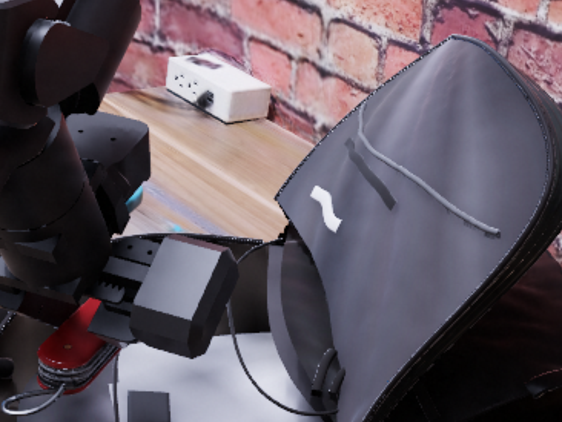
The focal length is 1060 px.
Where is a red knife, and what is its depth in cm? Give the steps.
Position in the image: (74, 355)
Opposite edges: (40, 345), (84, 389)
Size in pixels = sqrt((84 - 40)**2 + (389 - 345)**2) = 62 px
Real size ~ 3.6 cm
Distance from the camera = focal length * real size / size in pixels = 1060 * 3.6 / 62 = 61.5 cm
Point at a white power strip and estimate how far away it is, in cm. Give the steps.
Position in the image: (188, 77)
Opposite edges: (167, 63), (267, 115)
Size in pixels = sqrt((267 - 167)**2 + (115 - 63)**2) = 113 px
Real size ~ 15.8 cm
Distance from the camera = focal length * real size / size in pixels = 1060 * 15.8 / 113 = 148.2 cm
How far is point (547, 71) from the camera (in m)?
1.07
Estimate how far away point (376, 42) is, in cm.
123.1
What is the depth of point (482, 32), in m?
1.11
